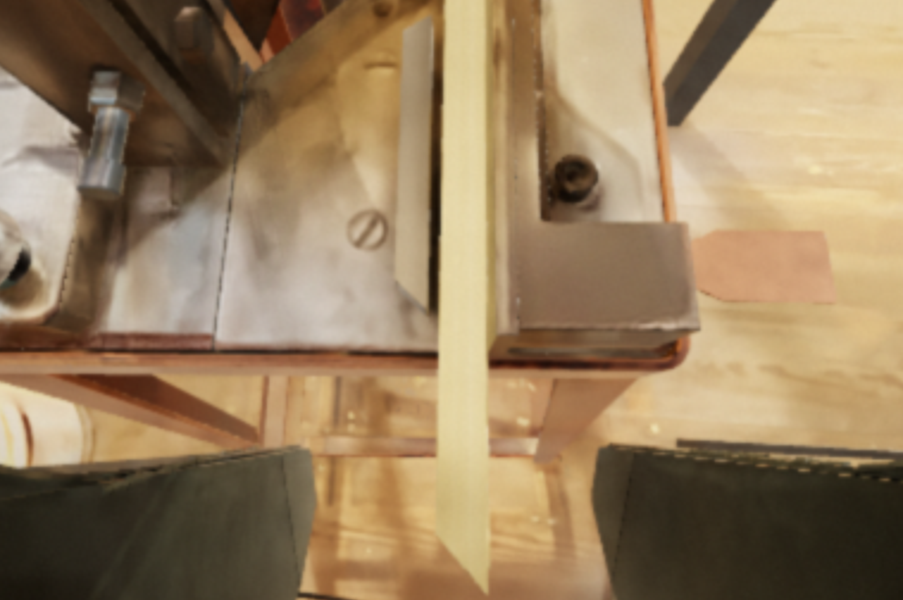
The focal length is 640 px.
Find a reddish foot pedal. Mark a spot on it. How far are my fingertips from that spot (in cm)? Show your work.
Where the fingertips would meet: pixel (452, 436), depth ≈ 9.7 cm
Reddish foot pedal: pixel (720, 277), depth ≈ 72.7 cm
Ahead = object depth - fingertip depth = 72.7 - 9.7 = 63.0 cm
Right of the fingertips ≈ 31.5 cm
Down from the fingertips ≈ 3.6 cm
Distance = sqrt(ahead^2 + right^2 + down^2) = sqrt(63.0^2 + 31.5^2 + 3.6^2) = 70.5 cm
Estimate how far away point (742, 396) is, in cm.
108.3
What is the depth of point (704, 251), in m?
0.74
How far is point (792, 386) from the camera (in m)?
1.09
